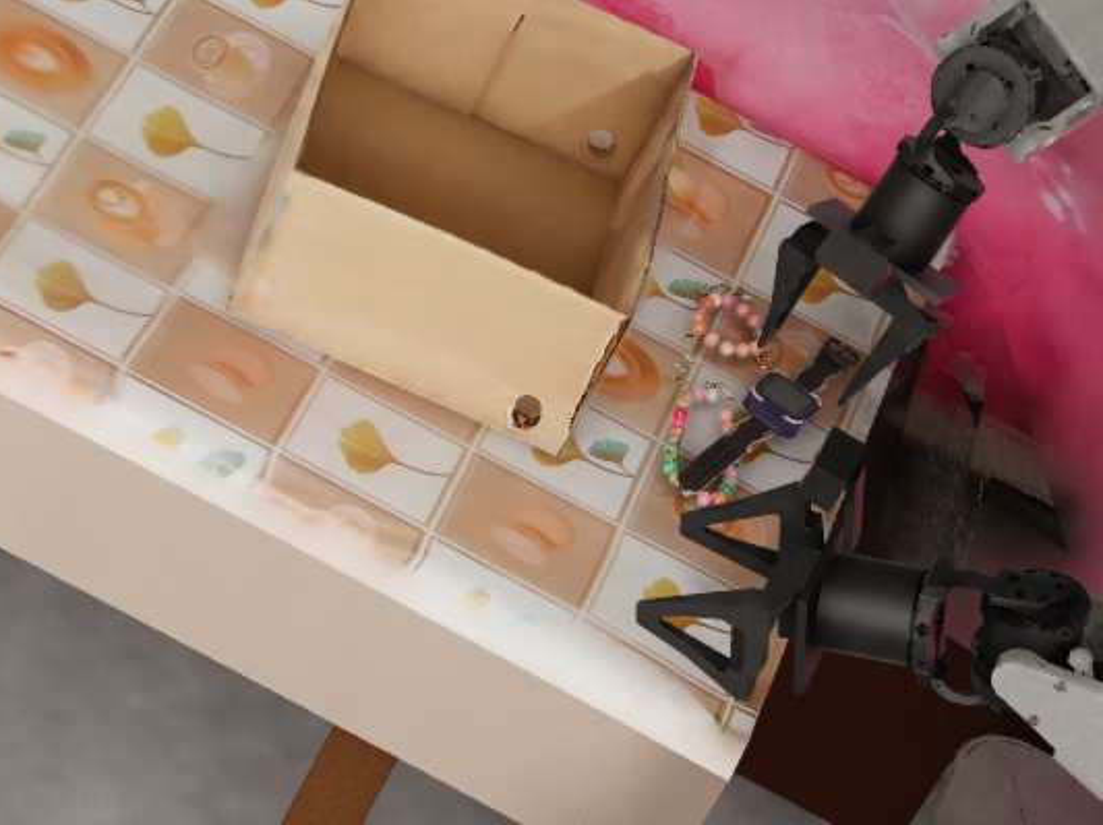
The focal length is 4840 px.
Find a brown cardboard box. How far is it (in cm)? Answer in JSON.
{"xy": [481, 160], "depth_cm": 319.6}
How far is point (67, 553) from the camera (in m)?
2.918
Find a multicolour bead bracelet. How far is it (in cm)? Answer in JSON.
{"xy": [669, 455], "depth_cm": 303.1}
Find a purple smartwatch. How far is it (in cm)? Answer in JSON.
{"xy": [781, 400], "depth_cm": 310.6}
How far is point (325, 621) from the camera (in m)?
2.887
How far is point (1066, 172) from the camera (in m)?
3.407
